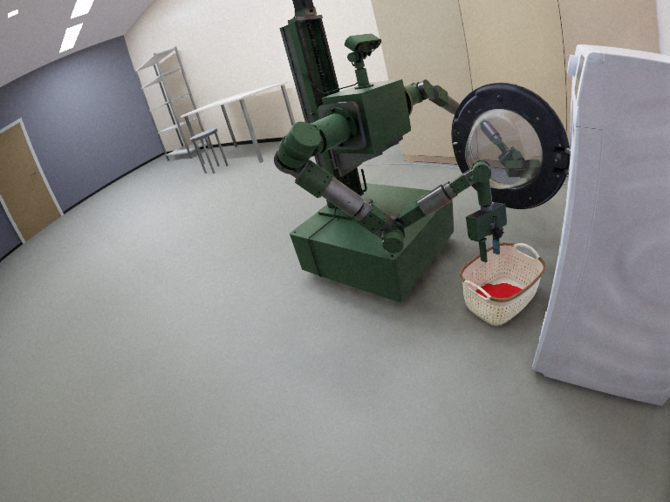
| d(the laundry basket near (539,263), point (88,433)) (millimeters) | 1839 |
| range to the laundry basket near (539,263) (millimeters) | 1009 |
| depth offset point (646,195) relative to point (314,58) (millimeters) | -694 |
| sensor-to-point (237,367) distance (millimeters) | 1131 |
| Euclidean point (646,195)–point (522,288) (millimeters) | 763 |
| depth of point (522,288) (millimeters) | 1111 |
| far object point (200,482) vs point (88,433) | point (88,433) |
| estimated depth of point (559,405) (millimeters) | 709 |
